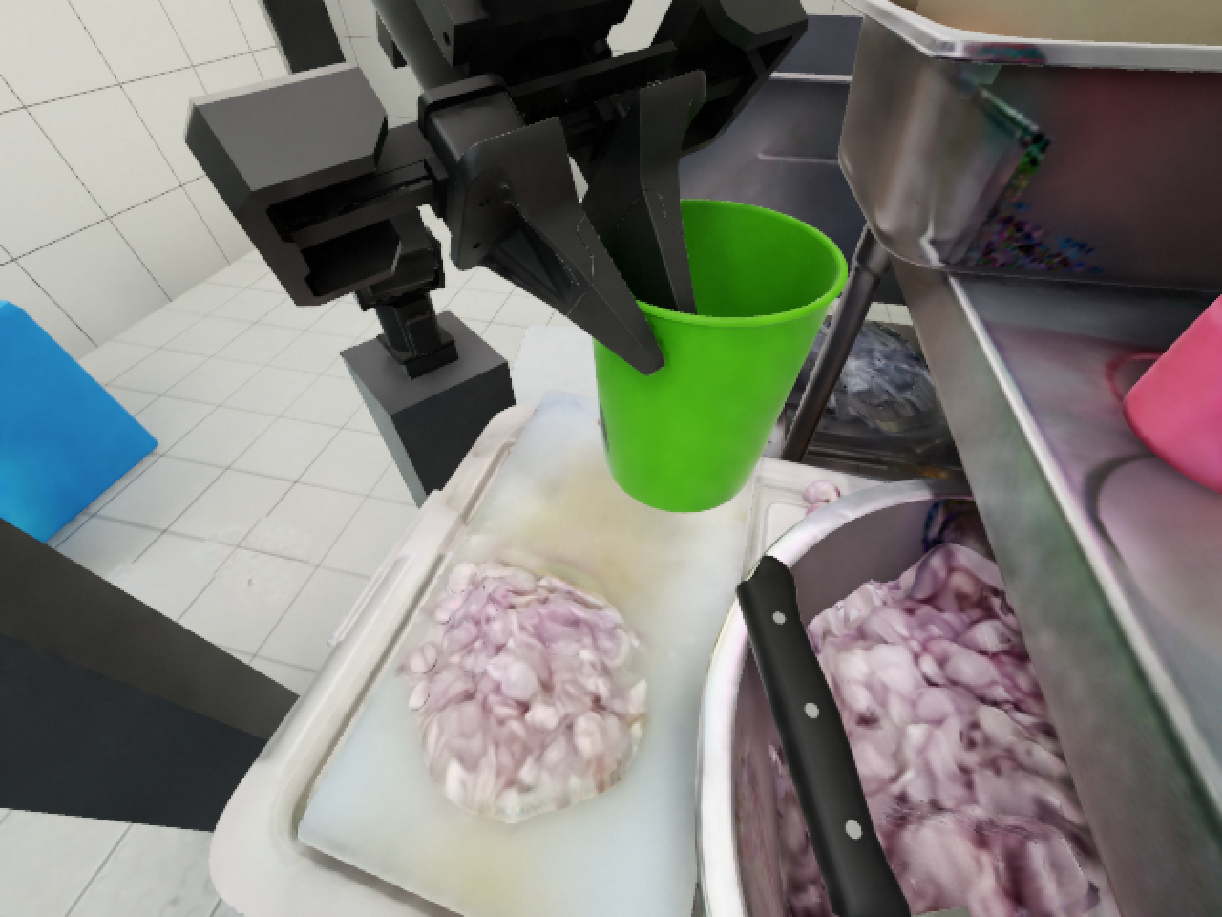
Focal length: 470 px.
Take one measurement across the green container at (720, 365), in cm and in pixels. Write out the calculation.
True size ≈ 14.1 cm
Edge pixels: (628, 494), (769, 209)
Size in pixels = sqrt((769 - 628)^2 + (494 - 209)^2) = 318 px
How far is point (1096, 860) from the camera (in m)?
0.161
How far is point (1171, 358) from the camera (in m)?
0.176
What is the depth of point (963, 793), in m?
0.189
